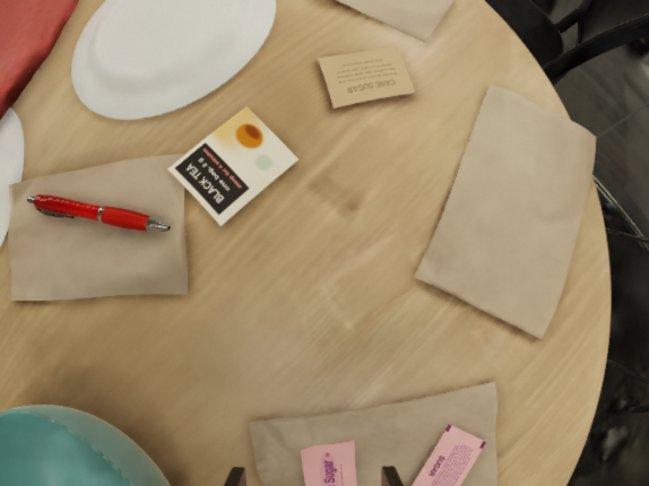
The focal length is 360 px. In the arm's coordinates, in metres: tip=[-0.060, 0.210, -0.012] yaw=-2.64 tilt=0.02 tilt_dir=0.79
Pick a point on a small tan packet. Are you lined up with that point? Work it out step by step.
Small tan packet: at (360, 70)
Spot straight below the gripper: (316, 441)
Gap right in the picture ≈ 0.031 m
Gap up in the picture ≈ 0.249 m
Picture right, in the arm's axes = (cos(yaw), sin(yaw)) = (cos(-2.64), sin(-2.64)) = (-0.877, -0.481)
Picture up, in the arm's axes = (-sin(yaw), cos(yaw)) = (0.481, -0.877)
Move = gap right × picture right + gap up × picture up = 0.031 × (-0.877, -0.481) + 0.249 × (0.481, -0.877) = (0.093, -0.233) m
New position = tip + move = (-0.060, 0.210) + (0.093, -0.233) = (0.033, -0.023) m
Distance to move = √(0.093² + (-0.233)²) = 0.251 m
Lined up (within 0.02 m)? 0.251 ≥ 0.02, so no
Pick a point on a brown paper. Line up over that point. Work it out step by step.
Brown paper: at (517, 248)
Spot straight below the gripper: (316, 441)
Gap right in the picture ≈ 0.136 m
Gap up in the picture ≈ 0.123 m
Picture right, in the arm's axes = (cos(yaw), sin(yaw)) = (cos(-2.64), sin(-2.64)) = (-0.877, -0.481)
Picture up, in the arm's axes = (-sin(yaw), cos(yaw)) = (0.481, -0.877)
Move = gap right × picture right + gap up × picture up = 0.136 × (-0.877, -0.481) + 0.123 × (0.481, -0.877) = (-0.060, -0.173) m
New position = tip + move = (-0.060, 0.210) + (-0.060, -0.173) = (-0.120, 0.037) m
Distance to move = √((-0.060)² + (-0.173)²) = 0.183 m
Lined up to begin with (within 0.02 m)? 0.183 ≥ 0.02, so no
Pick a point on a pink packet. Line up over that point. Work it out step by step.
Pink packet: at (441, 461)
Spot straight below the gripper: (316, 441)
Gap right in the picture ≈ 0.083 m
Gap up in the picture ≈ -0.019 m
Picture right, in the arm's axes = (cos(yaw), sin(yaw)) = (cos(-2.64), sin(-2.64)) = (-0.877, -0.481)
Picture up, in the arm's axes = (-sin(yaw), cos(yaw)) = (0.481, -0.877)
Move = gap right × picture right + gap up × picture up = 0.083 × (-0.877, -0.481) + (-0.019) × (0.481, -0.877) = (-0.082, -0.023) m
New position = tip + move = (-0.060, 0.210) + (-0.082, -0.023) = (-0.142, 0.187) m
Distance to move = √((-0.082)² + (-0.023)²) = 0.085 m
Lined up to begin with (within 0.02 m)? 0.085 ≥ 0.02, so no
